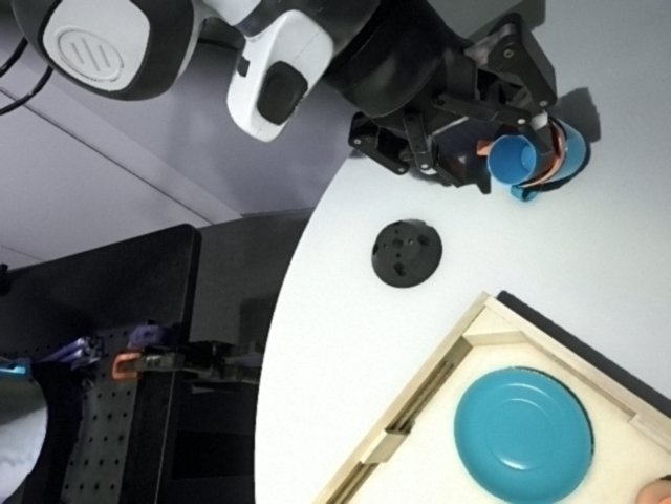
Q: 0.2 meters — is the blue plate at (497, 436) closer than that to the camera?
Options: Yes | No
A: No
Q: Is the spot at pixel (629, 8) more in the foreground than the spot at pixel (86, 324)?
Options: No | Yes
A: Yes
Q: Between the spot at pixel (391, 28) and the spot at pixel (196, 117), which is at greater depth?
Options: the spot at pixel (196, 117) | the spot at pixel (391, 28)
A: the spot at pixel (196, 117)
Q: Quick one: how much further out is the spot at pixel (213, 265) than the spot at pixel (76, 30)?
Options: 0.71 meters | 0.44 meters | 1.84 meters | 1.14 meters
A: 1.84 meters
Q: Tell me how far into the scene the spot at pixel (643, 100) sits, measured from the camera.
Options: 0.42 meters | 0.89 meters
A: 0.42 meters
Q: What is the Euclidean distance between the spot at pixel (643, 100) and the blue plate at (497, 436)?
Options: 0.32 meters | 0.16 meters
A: 0.32 meters
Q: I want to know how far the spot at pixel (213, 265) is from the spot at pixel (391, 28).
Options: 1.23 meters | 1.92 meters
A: 1.92 meters
